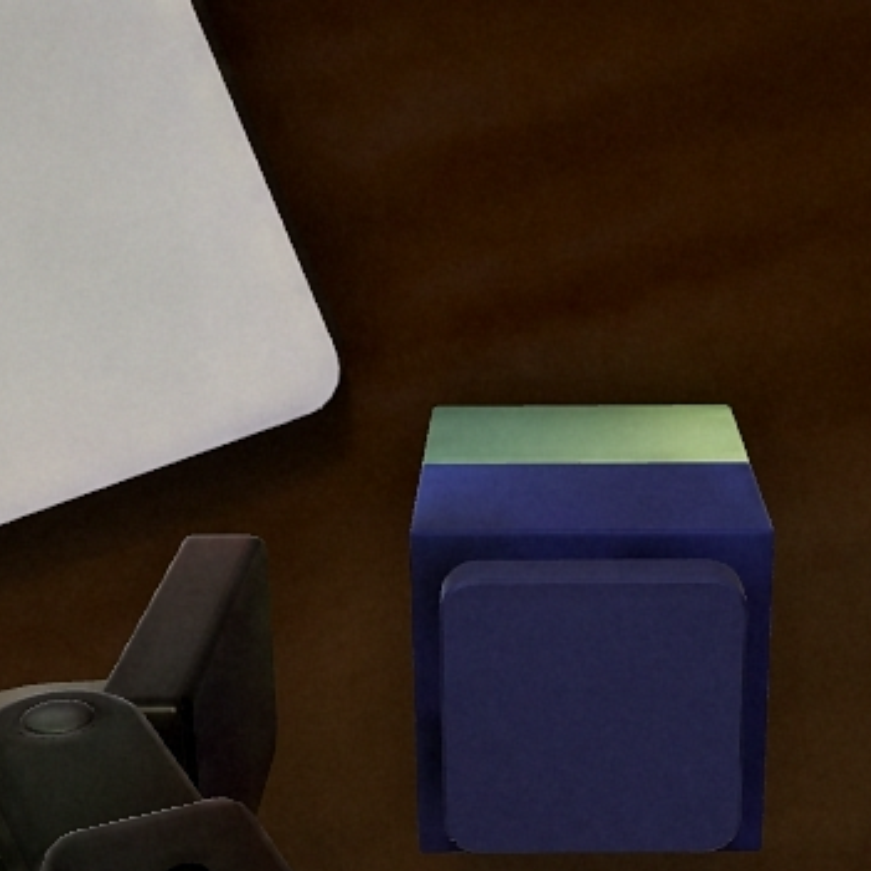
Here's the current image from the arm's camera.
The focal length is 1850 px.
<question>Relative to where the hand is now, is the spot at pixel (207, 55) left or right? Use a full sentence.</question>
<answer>To center on the spot at pixel (207, 55), the arm must translate left.</answer>
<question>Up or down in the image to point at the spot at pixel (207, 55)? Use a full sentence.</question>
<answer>For the jaws to point directly at the spot at pixel (207, 55), the camera frame direction is up.</answer>
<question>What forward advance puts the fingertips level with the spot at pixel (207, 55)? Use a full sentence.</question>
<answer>The forward distance from the fingertips along the approach axis to the spot at pixel (207, 55) is 2.1 centimeters.</answer>
